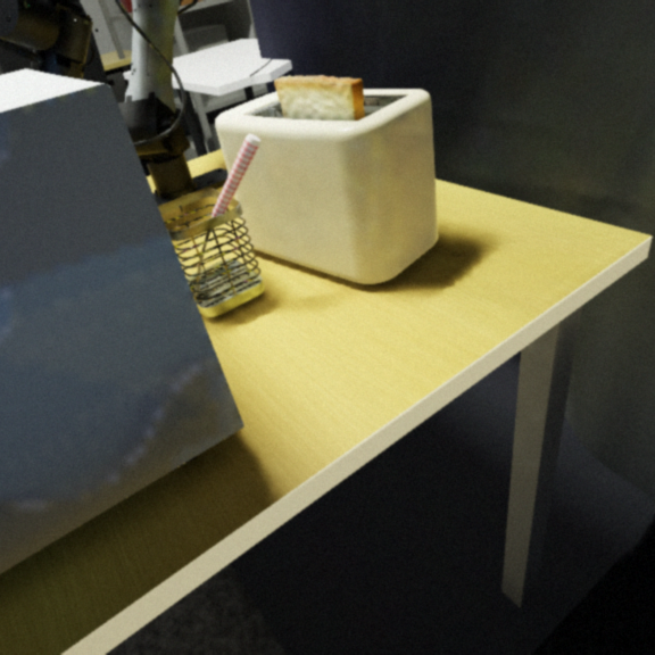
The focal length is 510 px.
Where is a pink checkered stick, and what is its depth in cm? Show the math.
Location: (247, 146)
Endpoints: (215, 215), (255, 135)
Size in pixels = √((255 - 215)² + (215 - 135)²) = 89 px
True size ≈ 8.5 cm
Depth = focal length · true size / size in pixels = 510 · 8.5 / 89 = 48.7 cm
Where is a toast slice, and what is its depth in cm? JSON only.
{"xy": [332, 100], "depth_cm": 46.0}
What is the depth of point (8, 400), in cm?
27.1
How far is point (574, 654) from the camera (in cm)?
87.8
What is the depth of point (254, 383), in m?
0.444
